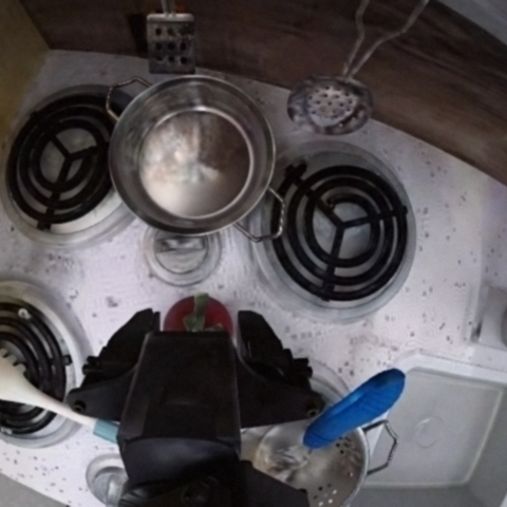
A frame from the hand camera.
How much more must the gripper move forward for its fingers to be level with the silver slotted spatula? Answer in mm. 35mm
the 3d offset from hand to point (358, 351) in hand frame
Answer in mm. 115mm right, 46mm down, 31mm forward
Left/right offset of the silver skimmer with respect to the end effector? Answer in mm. 60mm right
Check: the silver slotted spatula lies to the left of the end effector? yes
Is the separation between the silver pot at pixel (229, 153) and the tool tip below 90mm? no
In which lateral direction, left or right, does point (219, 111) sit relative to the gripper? right
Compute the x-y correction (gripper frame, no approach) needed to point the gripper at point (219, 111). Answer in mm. 12mm right, 115mm up
